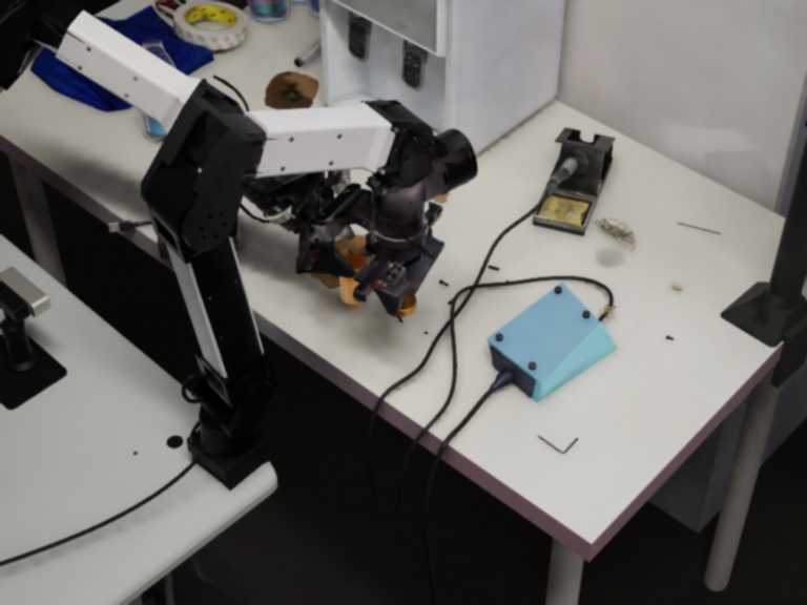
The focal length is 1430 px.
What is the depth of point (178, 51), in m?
2.16
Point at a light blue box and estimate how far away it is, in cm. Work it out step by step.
Position in the image: (541, 351)
Endpoints: (492, 388), (592, 313)
Size in pixels = sqrt((592 - 492)^2 + (388 - 313)^2) = 125 px
Physical size: about 15.5 cm
Distance from the camera = focal length * physical size / size in pixels = 1430 * 15.5 / 125 = 177.3 cm
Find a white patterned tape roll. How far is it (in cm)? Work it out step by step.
Position in the image: (212, 41)
Endpoints: (173, 24), (246, 24)
Size in pixels = 246 - 173 = 73 px
Physical size: about 11.2 cm
Distance from the camera = focal length * physical size / size in pixels = 1430 * 11.2 / 73 = 219.4 cm
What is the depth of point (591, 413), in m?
1.68
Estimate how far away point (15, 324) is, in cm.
166.4
